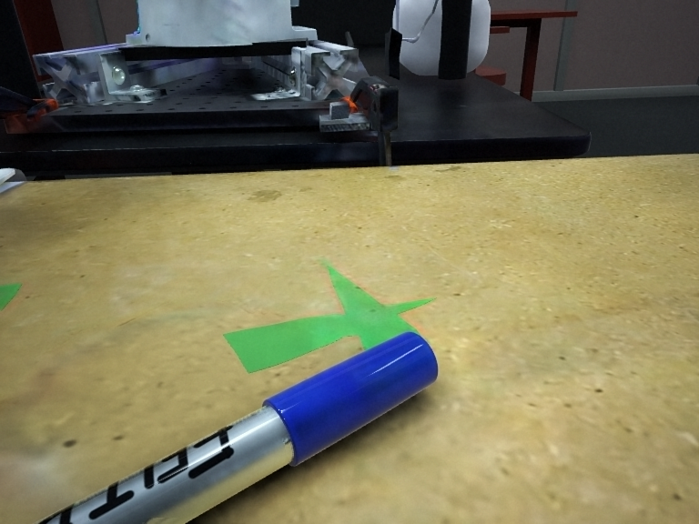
**I'd like to know which is nearer the camera: the spot at (x=286, y=169) or the spot at (x=41, y=418).**
The spot at (x=41, y=418) sits closer.

**The blue capped marker pen at (x=139, y=492) — depth? Round it.**
10 cm from the camera.

**Distance of the spot at (x=268, y=86) from the lens? Round it.**
Approximately 50 cm.

**Work out how far the spot at (x=419, y=136) is from the blue capped marker pen at (x=139, y=492). Round it.**
Somewhere around 33 cm.

**Is it the spot at (x=25, y=504) or the spot at (x=357, y=259) that's farther from the camera?**
The more distant is the spot at (x=357, y=259).

**am i right that the spot at (x=419, y=136) is further from camera than the spot at (x=184, y=251)**
Yes

